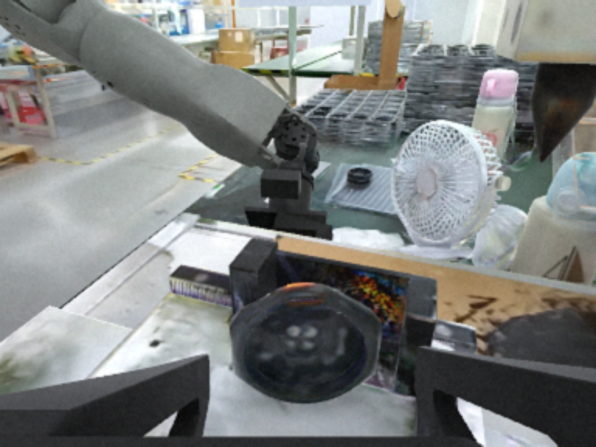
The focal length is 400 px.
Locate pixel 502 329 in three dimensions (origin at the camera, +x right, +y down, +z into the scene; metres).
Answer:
(0.121, 0.063, 0.240)

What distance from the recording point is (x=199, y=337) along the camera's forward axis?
0.18 m

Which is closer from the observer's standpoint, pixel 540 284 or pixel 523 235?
pixel 540 284

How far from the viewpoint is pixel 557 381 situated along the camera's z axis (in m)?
0.06

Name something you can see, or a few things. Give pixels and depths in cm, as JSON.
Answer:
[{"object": "round black housing", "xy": [318, 342], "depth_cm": 14.6}, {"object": "white desk fan", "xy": [440, 165], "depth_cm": 48.5}, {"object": "cream bottle", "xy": [494, 95], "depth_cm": 79.5}]

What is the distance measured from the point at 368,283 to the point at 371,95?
1.29 m

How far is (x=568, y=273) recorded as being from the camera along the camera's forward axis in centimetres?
45.1

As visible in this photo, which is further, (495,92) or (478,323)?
(495,92)

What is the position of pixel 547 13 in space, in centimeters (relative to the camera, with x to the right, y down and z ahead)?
(8.5, -7.2, 13.9)

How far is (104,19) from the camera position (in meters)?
0.51

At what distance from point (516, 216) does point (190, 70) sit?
46.7 centimetres

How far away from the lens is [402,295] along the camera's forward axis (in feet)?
0.53

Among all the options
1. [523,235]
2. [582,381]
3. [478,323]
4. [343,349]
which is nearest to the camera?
[582,381]

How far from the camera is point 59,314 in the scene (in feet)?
0.71

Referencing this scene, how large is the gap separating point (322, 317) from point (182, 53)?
49.7cm

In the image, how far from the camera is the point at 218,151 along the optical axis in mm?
578

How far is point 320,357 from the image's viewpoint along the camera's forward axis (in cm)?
15.1

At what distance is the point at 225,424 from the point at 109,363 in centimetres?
6.0
